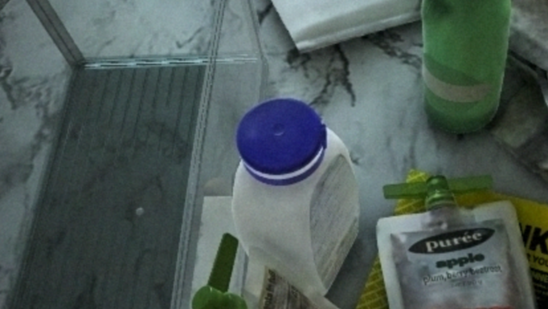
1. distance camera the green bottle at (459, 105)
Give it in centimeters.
43.7
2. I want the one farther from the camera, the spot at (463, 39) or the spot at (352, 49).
spot at (352, 49)
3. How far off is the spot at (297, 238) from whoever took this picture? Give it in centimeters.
35.3
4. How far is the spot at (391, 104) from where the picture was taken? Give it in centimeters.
48.7
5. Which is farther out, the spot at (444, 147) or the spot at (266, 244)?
spot at (444, 147)
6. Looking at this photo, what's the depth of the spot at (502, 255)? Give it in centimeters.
40.3
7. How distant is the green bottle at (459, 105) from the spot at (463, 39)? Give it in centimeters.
5.8
